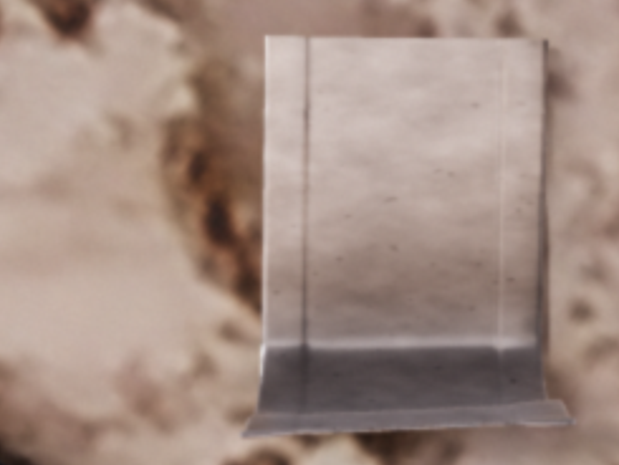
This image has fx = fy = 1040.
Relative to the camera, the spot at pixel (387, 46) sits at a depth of 19.7 cm.
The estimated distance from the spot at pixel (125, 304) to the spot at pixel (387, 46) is 7.1 cm.
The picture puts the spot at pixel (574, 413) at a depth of 20.1 cm.
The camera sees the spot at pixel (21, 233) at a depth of 20.6 cm.
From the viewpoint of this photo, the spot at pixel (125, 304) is 20.6 cm away.
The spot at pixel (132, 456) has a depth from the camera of 20.7 cm.
